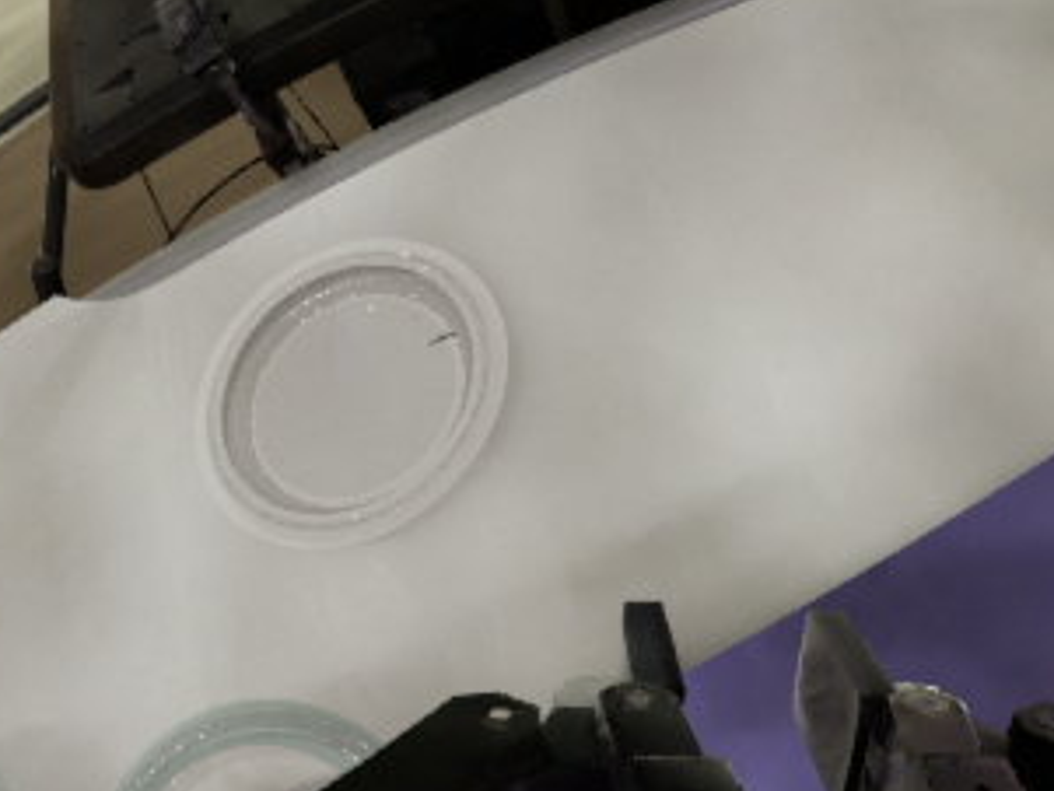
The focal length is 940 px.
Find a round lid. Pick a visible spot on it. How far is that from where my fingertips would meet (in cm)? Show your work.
Where the fingertips would meet: pixel (728, 654), depth ≈ 17.0 cm
Round lid: pixel (397, 369), depth ≈ 36.2 cm
Ahead = object depth - fingertip depth = 36.2 - 17.0 = 19.2 cm
Right of the fingertips ≈ -9.6 cm
Down from the fingertips ≈ -7.9 cm
Distance = √(ahead² + right² + down²) = √(19.2² + (-9.6)² + (-7.9)²) = 22.9 cm
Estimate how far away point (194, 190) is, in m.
1.46
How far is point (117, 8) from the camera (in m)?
0.46
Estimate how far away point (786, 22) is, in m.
0.39
